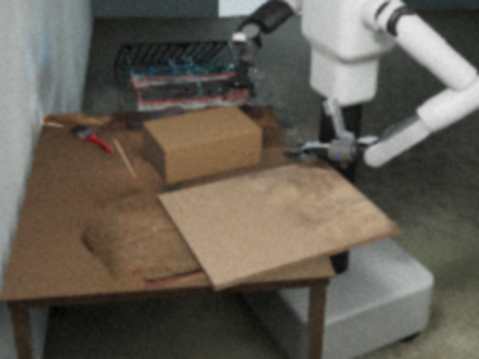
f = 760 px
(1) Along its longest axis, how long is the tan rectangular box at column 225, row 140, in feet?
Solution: 1.2 feet
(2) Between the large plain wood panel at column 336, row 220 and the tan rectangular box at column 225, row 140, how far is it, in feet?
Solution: 1.4 feet
